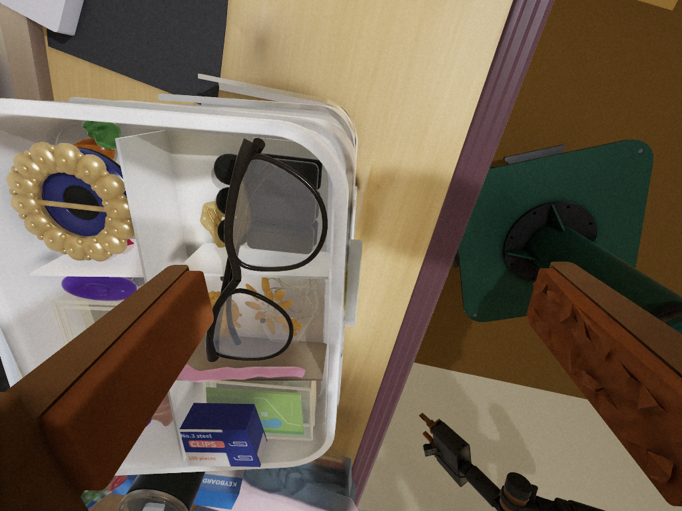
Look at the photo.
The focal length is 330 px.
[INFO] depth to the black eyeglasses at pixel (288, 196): 15.2 cm
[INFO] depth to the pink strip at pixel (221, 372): 22.3 cm
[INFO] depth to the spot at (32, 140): 19.2 cm
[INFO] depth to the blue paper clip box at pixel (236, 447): 23.1 cm
